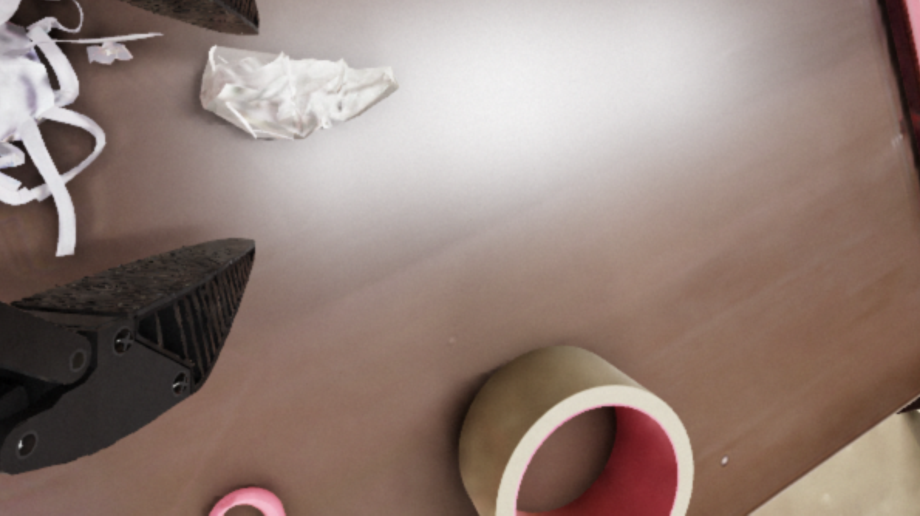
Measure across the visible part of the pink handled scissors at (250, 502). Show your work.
Physical size ≈ 2.3 cm
Edge pixels: (219, 502), (279, 502)
Size in pixels = 279 - 219 = 60 px
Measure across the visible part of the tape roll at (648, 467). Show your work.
Physical size ≈ 9.7 cm
Edge pixels: (462, 431), (684, 431)
Size in pixels = 684 - 462 = 222 px
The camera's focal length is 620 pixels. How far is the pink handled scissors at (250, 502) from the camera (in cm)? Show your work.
Depth = focal length · physical size / size in pixels = 620 · 2.3 / 60 = 23.8 cm
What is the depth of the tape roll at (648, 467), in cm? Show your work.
Depth = focal length · physical size / size in pixels = 620 · 9.7 / 222 = 27.1 cm
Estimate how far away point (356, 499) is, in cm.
27.3
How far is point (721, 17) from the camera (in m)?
0.316
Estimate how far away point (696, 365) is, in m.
0.328
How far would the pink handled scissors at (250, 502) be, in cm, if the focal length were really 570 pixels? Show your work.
Depth = focal length · physical size / size in pixels = 570 · 2.3 / 60 = 21.9 cm
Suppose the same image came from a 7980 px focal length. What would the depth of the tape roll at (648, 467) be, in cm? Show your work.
Depth = focal length · physical size / size in pixels = 7980 · 9.7 / 222 = 348.7 cm
